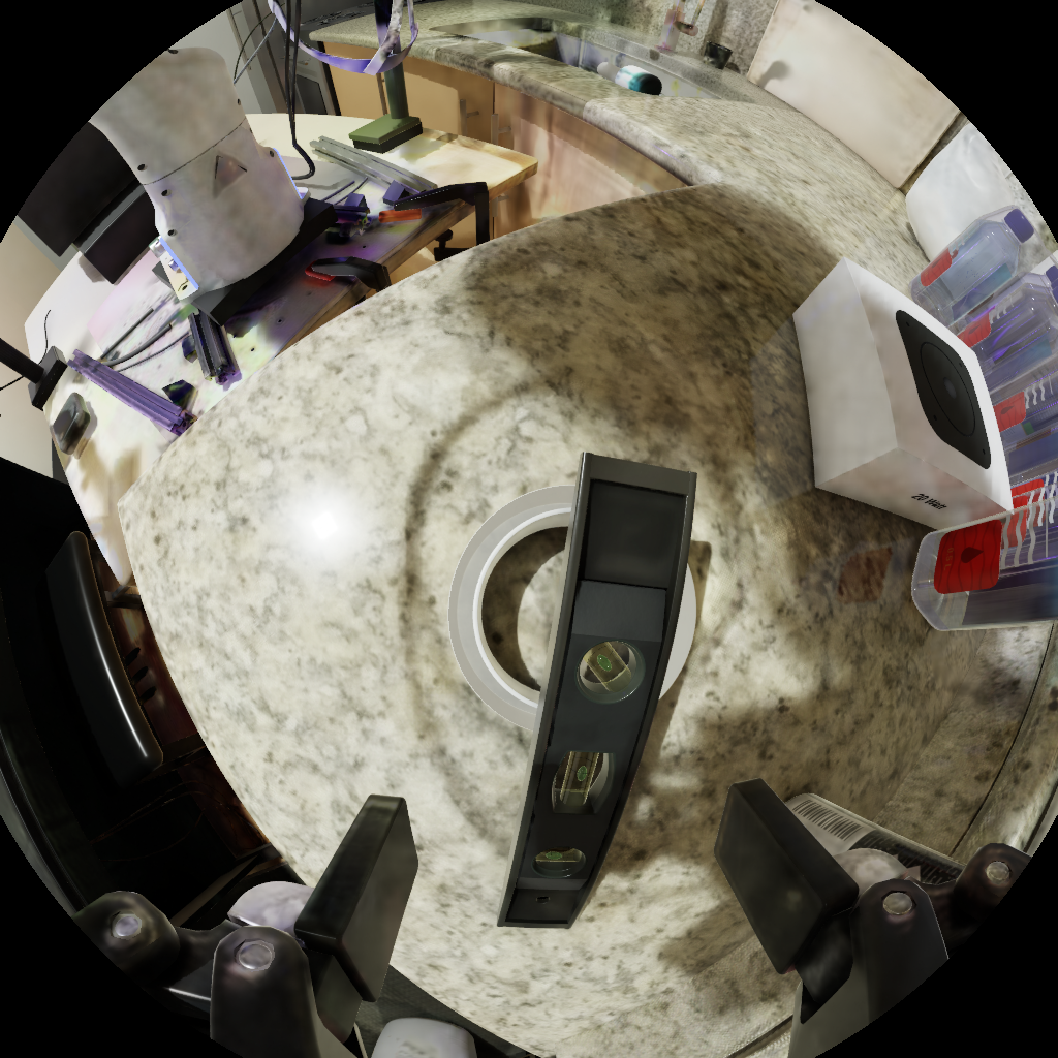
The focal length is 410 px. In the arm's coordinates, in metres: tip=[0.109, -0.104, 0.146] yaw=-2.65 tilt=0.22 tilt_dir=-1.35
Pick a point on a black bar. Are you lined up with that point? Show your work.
Black bar: pixel (569, 836)
Going straight down, the gripper lands at: (543, 740)
Gap right in the picture ≈ 0.012 m
Gap up in the picture ≈ -0.048 m
Picture right, in the arm's axes = (cos(yaw), sin(yaw)) = (cos(-2.65), sin(-2.65)) = (-0.882, -0.472)
Picture up, in the arm's axes = (-sin(yaw), cos(yaw)) = (0.472, -0.882)
Move = gap right * picture right + gap up * picture up = 0.012 * (-0.882, -0.472) + (-0.048) * (0.472, -0.882) = (-0.033, 0.037) m
Goal = tip + move = (0.109, -0.104) + (-0.033, 0.037) = (0.076, -0.067) m
Distance to move = sqrt((-0.033)^2 + 0.037^2) = 0.050 m
Lined up (within 0.02 m)? 0.050 >= 0.02, so no
